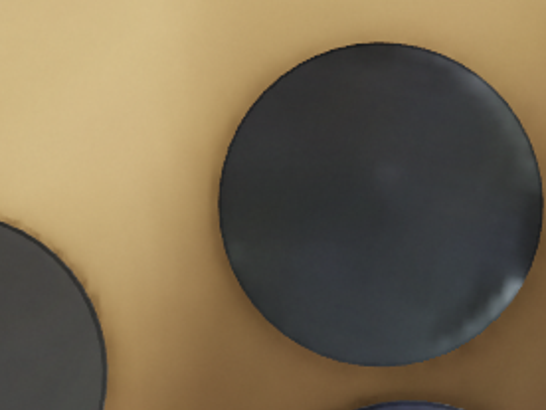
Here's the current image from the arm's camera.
**How much distance separates the camera from pixel (418, 147)?
[a] 17 cm [b] 11 cm**
a

**Estimate the camera's range to pixel (279, 248).
[a] 28 cm [b] 17 cm [c] 46 cm [d] 76 cm**
b

**So how far away from us is pixel (511, 38) in this picture?
[a] 4 cm [b] 36 cm [c] 8 cm [d] 17 cm**
d

**Tell me the distance from the viewpoint to pixel (155, 64).
[a] 3 cm [b] 17 cm [c] 5 cm [d] 9 cm**
b

**Range to pixel (485, 6)?
[a] 17 cm [b] 32 cm [c] 60 cm**
a

**Find the depth of pixel (539, 355).
[a] 8 cm [b] 17 cm**
b

**Need depth of pixel (418, 179) from the camera.
[a] 17 cm [b] 32 cm**
a

